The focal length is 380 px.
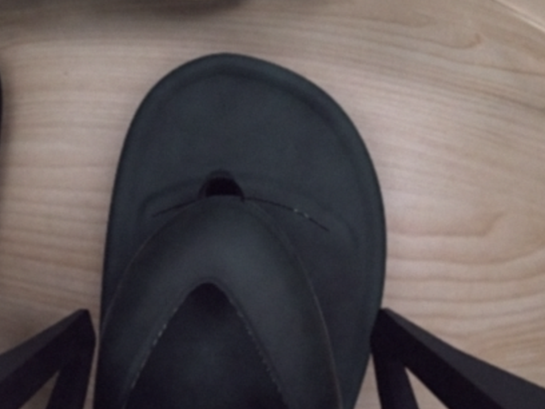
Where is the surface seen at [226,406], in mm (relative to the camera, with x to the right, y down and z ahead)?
(-17, 81, 137)

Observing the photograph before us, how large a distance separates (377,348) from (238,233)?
0.182 ft

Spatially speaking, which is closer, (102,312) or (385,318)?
(385,318)

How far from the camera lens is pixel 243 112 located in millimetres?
147

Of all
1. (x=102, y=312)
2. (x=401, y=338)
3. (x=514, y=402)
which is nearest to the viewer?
(x=514, y=402)

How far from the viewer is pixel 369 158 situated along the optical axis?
15.0 cm

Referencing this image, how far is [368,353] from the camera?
0.468ft

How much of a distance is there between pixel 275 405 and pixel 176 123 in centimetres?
12.0

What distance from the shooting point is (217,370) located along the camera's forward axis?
0.14 m

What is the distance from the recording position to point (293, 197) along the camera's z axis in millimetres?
146

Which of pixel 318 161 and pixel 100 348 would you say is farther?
pixel 318 161

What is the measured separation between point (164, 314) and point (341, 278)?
7.5 centimetres

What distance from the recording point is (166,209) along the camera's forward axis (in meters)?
0.14

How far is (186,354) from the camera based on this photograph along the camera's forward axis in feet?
0.45

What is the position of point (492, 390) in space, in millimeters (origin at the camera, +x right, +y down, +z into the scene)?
(43, 34, 58)

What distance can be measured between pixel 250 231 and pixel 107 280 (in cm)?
6.4

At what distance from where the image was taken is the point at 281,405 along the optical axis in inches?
5.49
